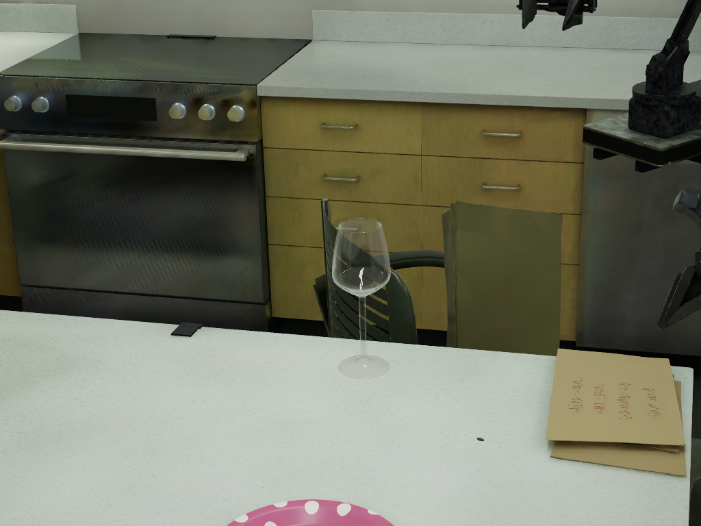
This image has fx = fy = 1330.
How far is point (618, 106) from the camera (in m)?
3.576
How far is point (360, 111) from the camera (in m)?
3.795
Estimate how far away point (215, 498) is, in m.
1.636
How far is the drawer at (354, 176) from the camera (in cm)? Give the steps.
True size ≈ 47.4 cm
Edge pixels: (264, 172), (421, 179)
Size in the image = √((421 - 264)² + (179 - 172)²) = 157 px
Distance from the camera = focal length · true size / size in the image = 1330 · 47.4 / 157 = 401.5 cm
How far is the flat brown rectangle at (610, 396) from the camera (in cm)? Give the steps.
True size ≈ 16.9 cm
Edge pixels: (551, 394), (676, 400)
Size in the image = √((676 - 551)² + (400 - 394)²) = 125 px
Distance from the camera = focal length · true size / size in the image = 1330 · 16.9 / 125 = 179.8 cm
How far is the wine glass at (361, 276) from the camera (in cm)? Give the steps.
True size ≈ 23.5 cm
Edge pixels: (361, 217), (361, 378)
Size in the image = 378 - 217 = 161 px
Distance from the camera = focal length · true size / size in the image = 1330 · 23.5 / 161 = 194.1 cm
